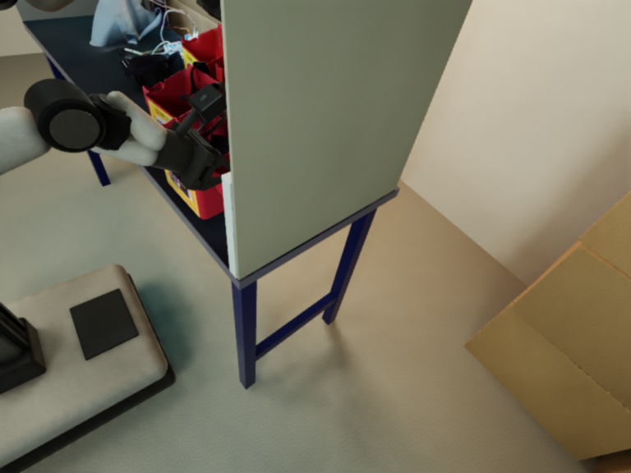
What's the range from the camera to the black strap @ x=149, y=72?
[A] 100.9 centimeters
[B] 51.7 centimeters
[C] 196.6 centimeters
[A] 100.9 centimeters
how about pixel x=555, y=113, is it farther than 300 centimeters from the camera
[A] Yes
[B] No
[B] No
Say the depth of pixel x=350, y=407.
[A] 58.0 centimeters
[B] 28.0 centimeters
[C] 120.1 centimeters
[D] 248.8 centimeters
[C] 120.1 centimeters
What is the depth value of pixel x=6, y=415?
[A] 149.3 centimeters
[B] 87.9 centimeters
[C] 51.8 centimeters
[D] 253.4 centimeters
[B] 87.9 centimeters
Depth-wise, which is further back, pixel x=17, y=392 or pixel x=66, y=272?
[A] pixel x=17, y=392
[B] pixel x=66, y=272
[B] pixel x=66, y=272
